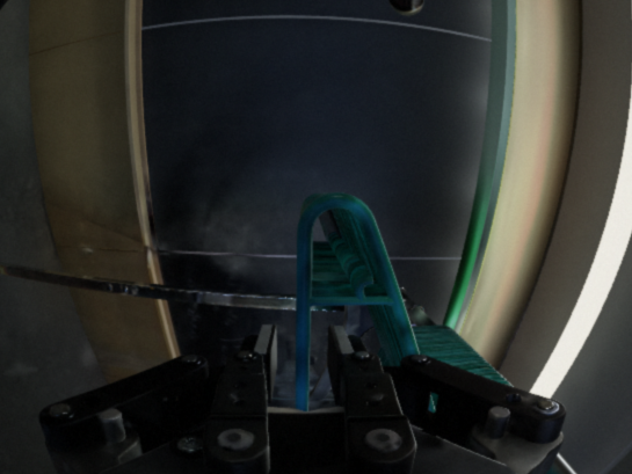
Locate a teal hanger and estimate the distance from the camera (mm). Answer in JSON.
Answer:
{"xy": [383, 261], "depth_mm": 194}

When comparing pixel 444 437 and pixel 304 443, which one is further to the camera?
pixel 444 437

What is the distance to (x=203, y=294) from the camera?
0.617 meters

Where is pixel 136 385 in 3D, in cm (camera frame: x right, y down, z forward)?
(-4.9, 4.2, 7.9)

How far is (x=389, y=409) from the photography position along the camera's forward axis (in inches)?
2.61

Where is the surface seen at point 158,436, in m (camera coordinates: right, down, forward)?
(-0.044, 0.058, 0.078)

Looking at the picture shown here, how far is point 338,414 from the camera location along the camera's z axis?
75 millimetres

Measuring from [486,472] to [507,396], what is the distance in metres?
0.032

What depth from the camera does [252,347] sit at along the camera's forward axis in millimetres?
130

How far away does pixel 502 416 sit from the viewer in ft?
0.213

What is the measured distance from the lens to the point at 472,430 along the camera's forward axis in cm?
7.1

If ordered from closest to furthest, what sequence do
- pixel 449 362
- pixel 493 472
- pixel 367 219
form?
pixel 493 472, pixel 367 219, pixel 449 362

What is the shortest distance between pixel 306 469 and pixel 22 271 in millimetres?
880

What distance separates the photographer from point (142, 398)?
0.074 m

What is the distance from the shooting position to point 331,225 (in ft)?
1.685

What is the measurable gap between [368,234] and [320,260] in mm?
128

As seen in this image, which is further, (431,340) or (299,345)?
(431,340)
